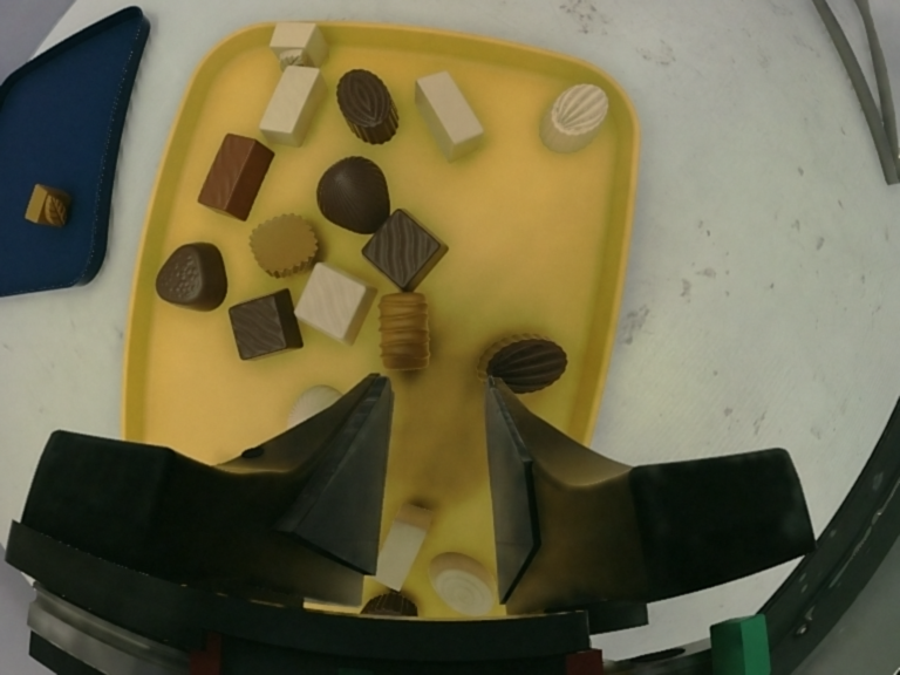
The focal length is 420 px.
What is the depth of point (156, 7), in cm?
16.6
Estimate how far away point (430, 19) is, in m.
0.170
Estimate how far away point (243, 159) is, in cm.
15.3
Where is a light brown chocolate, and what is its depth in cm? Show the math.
Location: (409, 339)
Edges: (402, 293), (405, 370)
Size in the image = √((405 - 402)² + (370 - 293)²) = 77 px
Actual size ≈ 3.0 cm
Distance = focal length · actual size / size in the image = 420 · 3.0 / 77 = 16.4 cm
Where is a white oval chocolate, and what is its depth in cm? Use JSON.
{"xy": [468, 586], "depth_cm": 16.8}
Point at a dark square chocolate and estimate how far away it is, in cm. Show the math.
Location: (420, 252)
Edges: (378, 228), (429, 272)
Size in the image = √((429 - 378)² + (272 - 228)²) = 67 px
Actual size ≈ 2.7 cm
Distance = focal length · actual size / size in the image = 420 · 2.7 / 67 = 16.9 cm
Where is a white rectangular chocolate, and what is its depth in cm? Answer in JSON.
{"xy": [451, 121], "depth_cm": 15.1}
